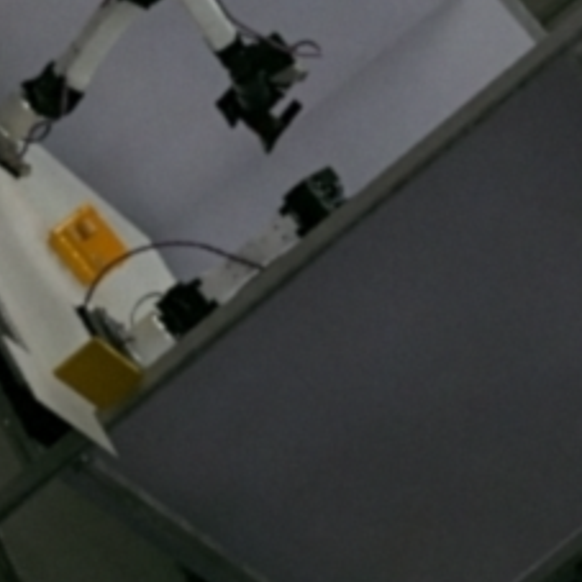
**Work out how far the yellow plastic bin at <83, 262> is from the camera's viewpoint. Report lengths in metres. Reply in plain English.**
The z-distance from the camera to the yellow plastic bin at <83, 262> is 4.4 meters.

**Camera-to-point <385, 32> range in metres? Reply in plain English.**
Seen from the camera, point <385, 32> lies at a depth of 5.3 meters.

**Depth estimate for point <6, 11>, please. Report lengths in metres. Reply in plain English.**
The camera is separated from point <6, 11> by 4.9 meters.

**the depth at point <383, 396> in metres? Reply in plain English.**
The range from the camera to point <383, 396> is 4.1 meters.

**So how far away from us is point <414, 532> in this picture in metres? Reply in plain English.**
By my estimate, point <414, 532> is 4.4 meters from the camera.

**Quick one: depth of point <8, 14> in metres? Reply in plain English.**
The photo places point <8, 14> at a depth of 4.9 meters.

